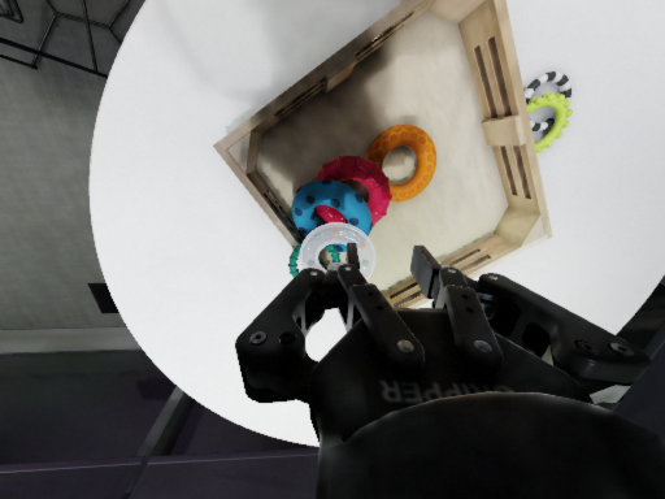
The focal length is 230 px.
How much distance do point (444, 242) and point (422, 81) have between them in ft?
0.679

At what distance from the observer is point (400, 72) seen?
251mm

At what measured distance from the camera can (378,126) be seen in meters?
0.271

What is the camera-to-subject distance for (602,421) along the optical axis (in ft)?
0.118

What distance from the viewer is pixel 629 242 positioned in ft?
1.219

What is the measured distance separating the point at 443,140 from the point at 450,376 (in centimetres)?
29.2

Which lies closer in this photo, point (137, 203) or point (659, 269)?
point (137, 203)

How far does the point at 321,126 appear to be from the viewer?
266mm

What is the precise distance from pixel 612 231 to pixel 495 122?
30.0cm

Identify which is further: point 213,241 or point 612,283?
point 612,283

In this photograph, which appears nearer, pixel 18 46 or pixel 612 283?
pixel 612 283

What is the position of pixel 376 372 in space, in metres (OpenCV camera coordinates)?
(0.014, 0.038, 0.072)

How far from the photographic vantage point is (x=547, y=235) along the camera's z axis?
11.44 inches

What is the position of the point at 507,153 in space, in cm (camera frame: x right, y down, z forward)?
(20.8, -11.4, 27.4)

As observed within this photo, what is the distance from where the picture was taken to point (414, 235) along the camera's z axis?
0.333 metres

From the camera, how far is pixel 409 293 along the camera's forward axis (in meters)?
0.339

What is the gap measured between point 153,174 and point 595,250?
25.76 inches
